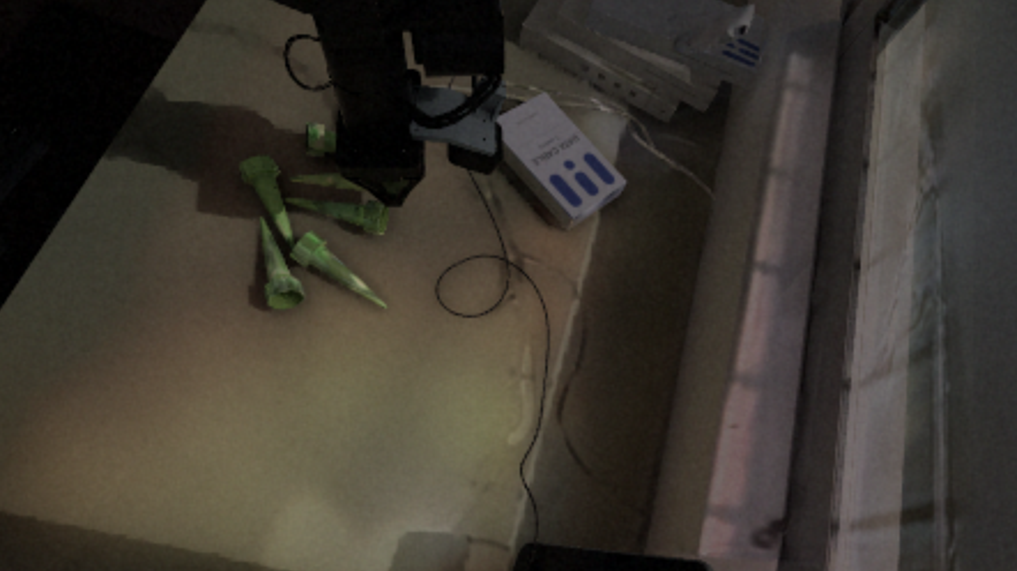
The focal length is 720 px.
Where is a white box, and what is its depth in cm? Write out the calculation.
Position in the image: (537, 162)
Edges: (510, 110), (600, 209)
Size in pixels = sqrt((600 - 510)^2 + (209 - 110)^2) = 134 px
Actual size ≈ 14.4 cm
Depth = focal length * actual size / size in pixels = 720 * 14.4 / 134 = 77.4 cm
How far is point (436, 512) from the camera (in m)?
0.648
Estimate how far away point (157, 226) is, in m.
0.664
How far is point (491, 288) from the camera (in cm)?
73.7
